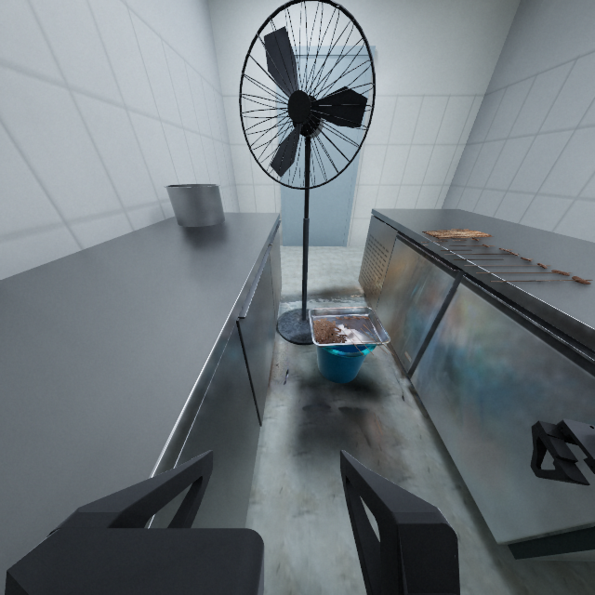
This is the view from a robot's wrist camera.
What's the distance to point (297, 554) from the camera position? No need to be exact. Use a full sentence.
The estimated depth of point (297, 554) from the camera is 65 centimeters.
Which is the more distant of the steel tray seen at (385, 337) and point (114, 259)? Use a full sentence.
Of the pair the steel tray seen at (385, 337) and point (114, 259), the one farther out is the steel tray seen at (385, 337).
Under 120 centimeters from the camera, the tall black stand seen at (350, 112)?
yes
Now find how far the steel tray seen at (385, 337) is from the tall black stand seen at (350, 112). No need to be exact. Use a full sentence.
Going straight from the tall black stand seen at (350, 112) to the steel tray seen at (385, 337) covers 99 centimeters.
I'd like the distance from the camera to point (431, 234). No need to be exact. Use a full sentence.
The distance between the lens and point (431, 234) is 97 centimeters.
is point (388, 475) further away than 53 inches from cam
no
